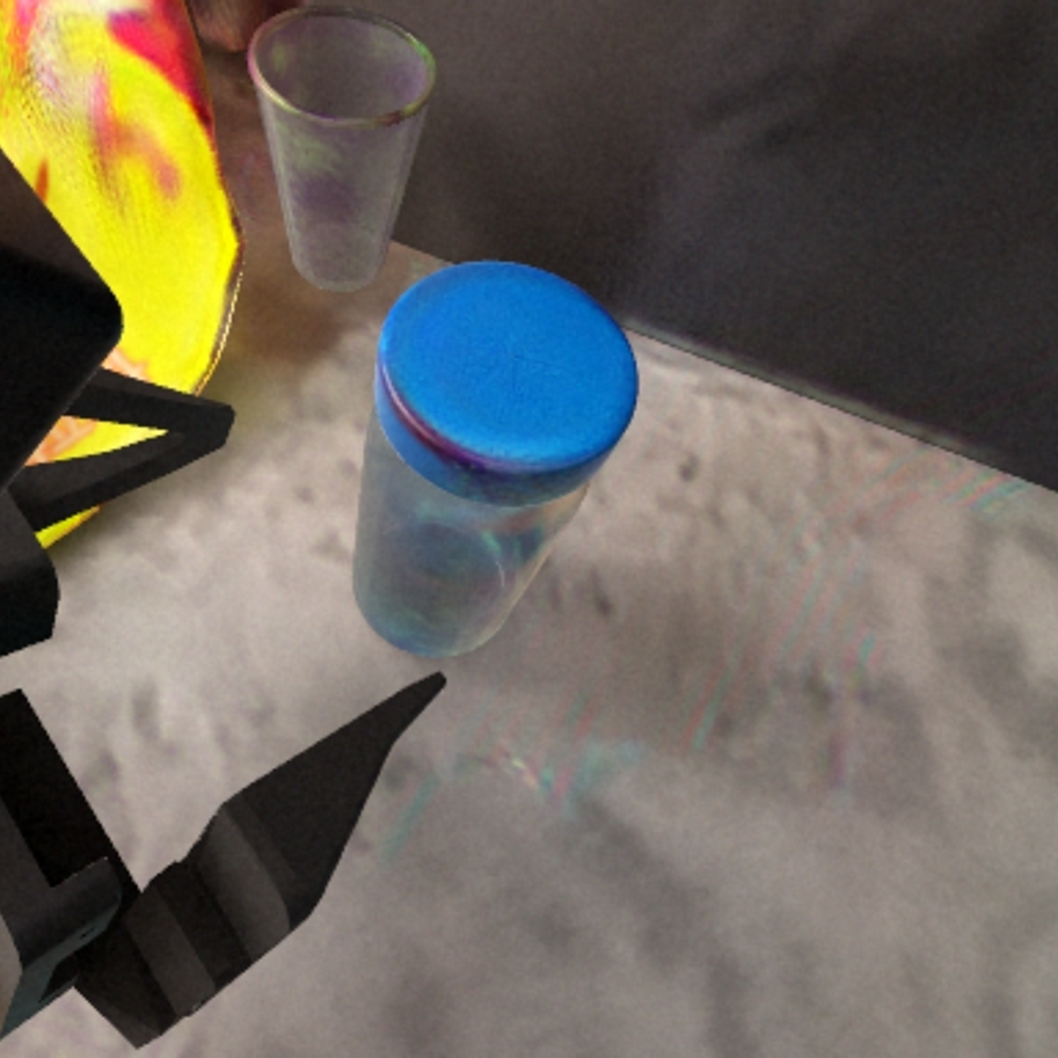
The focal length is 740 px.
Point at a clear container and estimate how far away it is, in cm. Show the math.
Position in the image: (326, 152)
Edge pixels: (270, 161), (424, 126)
Apparent span = √((424 - 270)² + (161 - 126)²) = 158 px
Physical span ≈ 5.9 cm
Depth = focal length × physical span / apparent span = 740 × 5.9 / 158 = 27.6 cm
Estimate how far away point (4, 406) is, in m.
0.06
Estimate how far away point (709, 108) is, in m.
0.28
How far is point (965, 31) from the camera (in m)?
0.24
